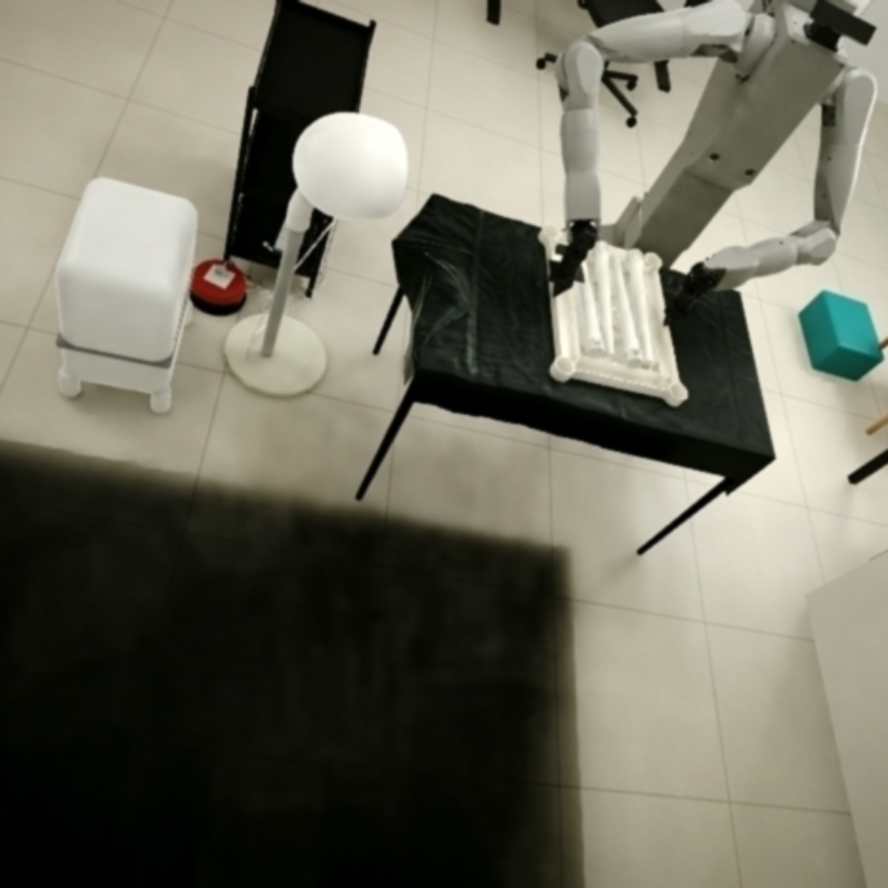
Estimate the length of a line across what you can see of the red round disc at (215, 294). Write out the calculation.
Physical size ≈ 19.8 cm
Endpoints: (203, 312), (236, 266)
Size in the image = √((236 - 203)² + (312 - 266)²) = 57 px
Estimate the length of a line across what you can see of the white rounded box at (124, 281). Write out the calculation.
Physical size ≈ 58.7 cm
Endpoints: (106, 385), (142, 188)
Size in the image = √((142 - 106)² + (385 - 188)²) = 200 px
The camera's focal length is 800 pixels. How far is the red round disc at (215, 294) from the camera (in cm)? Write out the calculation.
Distance = focal length · physical size / size in the image = 800 · 19.8 / 57 = 277.9 cm
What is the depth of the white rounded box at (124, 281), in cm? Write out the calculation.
Distance = focal length · physical size / size in the image = 800 · 58.7 / 200 = 234.8 cm
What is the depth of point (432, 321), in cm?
212.4
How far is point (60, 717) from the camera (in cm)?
201.3
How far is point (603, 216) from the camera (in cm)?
393.9
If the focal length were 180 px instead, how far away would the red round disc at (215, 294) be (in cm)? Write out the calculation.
Distance = focal length · physical size / size in the image = 180 · 19.8 / 57 = 62.5 cm
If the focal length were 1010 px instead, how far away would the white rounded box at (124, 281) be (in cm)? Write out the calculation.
Distance = focal length · physical size / size in the image = 1010 · 58.7 / 200 = 296.4 cm
